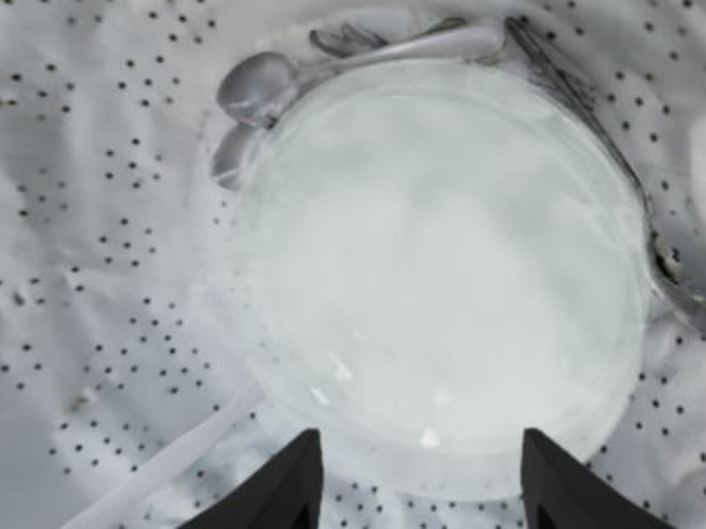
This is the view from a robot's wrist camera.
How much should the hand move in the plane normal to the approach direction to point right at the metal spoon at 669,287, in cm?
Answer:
10.8 cm right, 1.2 cm down
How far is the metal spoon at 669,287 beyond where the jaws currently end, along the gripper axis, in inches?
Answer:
4.6 in
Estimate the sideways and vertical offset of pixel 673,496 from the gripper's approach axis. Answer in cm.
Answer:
12.6 cm right, 12.0 cm down
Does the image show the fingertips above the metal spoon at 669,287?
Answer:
no
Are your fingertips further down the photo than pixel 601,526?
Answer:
no
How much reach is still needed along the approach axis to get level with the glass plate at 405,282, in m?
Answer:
0.179 m
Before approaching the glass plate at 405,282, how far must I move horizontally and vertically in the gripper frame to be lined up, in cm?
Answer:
0.6 cm left, 3.8 cm down
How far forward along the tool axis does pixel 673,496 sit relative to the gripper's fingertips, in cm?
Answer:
10.9 cm
